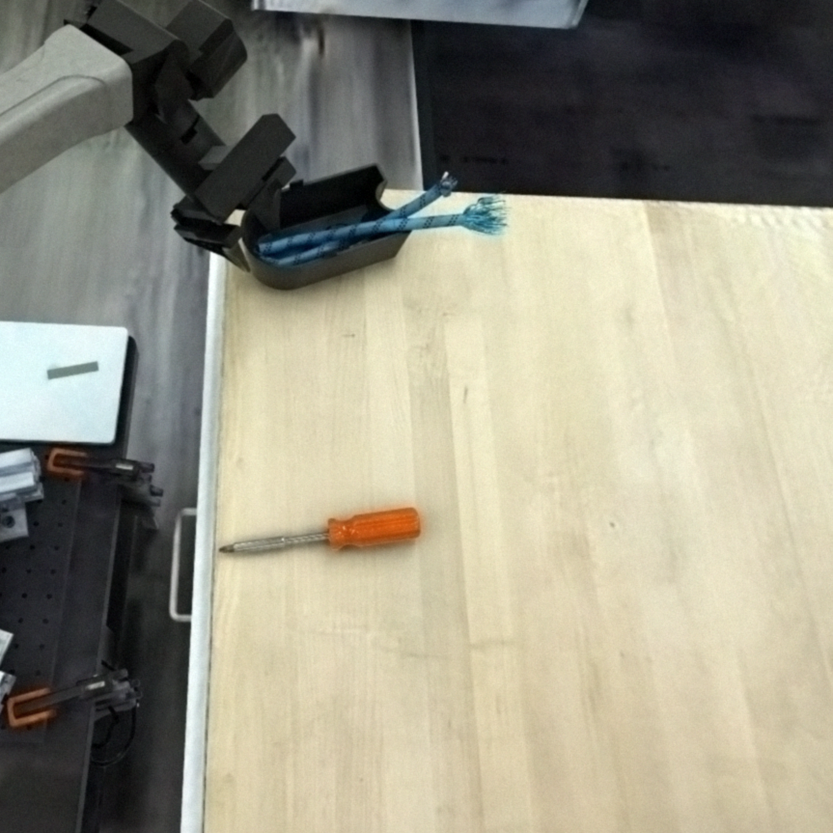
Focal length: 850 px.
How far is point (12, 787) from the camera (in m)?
0.82
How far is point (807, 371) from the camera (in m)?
0.94
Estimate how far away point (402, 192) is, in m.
0.99
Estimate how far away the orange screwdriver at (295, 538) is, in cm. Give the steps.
Actual span ≈ 18.9 cm
Opposite edges: (219, 550), (419, 521)
Apparent span = √((419 - 219)² + (550 - 521)²) = 202 px
Distance from the camera = focal length · actual span / apparent span = 850 · 18.9 / 202 = 79.5 cm
